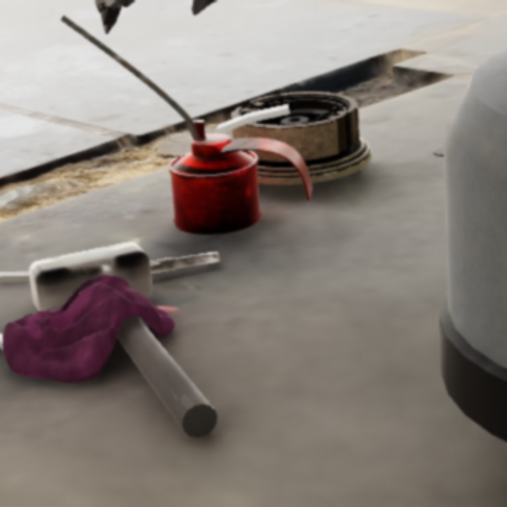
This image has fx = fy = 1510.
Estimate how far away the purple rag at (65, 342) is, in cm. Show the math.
Actual size: about 12.1 cm
Opposite edges: (12, 371), (147, 298)
Apparent size = sqrt((147 - 12)^2 + (371 - 298)^2) = 153 px
Depth = focal length * actual size / apparent size = 1510 * 12.1 / 153 = 119.4 cm
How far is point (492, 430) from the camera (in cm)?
89.4
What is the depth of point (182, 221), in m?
1.44
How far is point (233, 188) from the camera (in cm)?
141.0
